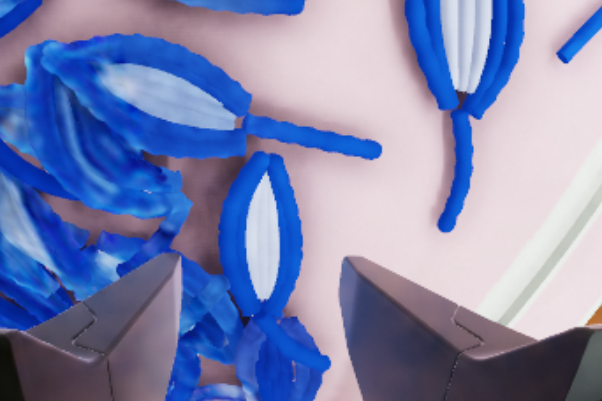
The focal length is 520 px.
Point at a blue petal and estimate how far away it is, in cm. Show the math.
Location: (268, 264)
Edge pixels: (223, 276), (302, 259)
Size in pixels = √((302 - 223)² + (276 - 259)²) = 81 px
Real size ≈ 2.4 cm
Distance from the camera = focal length × real size / size in pixels = 520 × 2.4 / 81 = 15.4 cm
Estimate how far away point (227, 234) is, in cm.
14.4
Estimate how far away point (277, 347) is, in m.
0.162
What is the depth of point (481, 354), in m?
0.060
